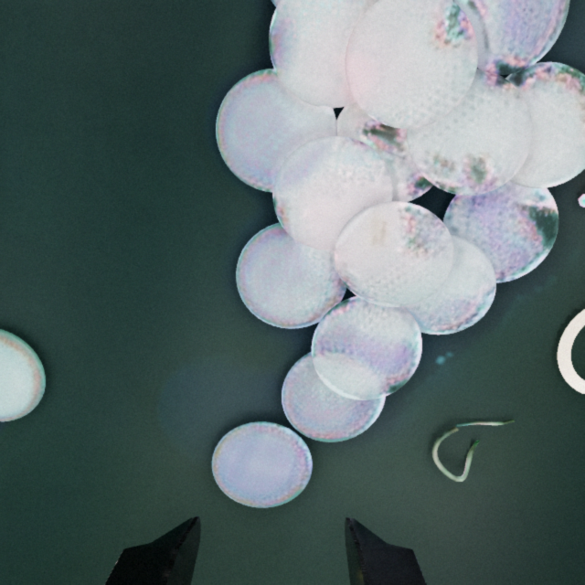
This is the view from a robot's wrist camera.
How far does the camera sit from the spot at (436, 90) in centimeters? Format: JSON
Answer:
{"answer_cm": 16.0}
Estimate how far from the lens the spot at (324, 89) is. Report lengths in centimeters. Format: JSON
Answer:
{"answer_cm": 16.4}
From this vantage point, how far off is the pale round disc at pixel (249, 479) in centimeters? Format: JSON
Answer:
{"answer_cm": 20.8}
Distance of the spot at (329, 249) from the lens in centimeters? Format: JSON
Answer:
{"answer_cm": 18.3}
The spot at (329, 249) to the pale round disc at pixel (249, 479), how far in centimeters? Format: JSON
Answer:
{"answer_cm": 7.9}
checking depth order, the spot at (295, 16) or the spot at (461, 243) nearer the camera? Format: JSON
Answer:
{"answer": "spot at (295, 16)"}
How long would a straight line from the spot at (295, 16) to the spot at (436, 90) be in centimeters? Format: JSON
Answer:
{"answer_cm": 3.8}
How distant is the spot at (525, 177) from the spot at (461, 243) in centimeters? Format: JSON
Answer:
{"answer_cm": 2.4}
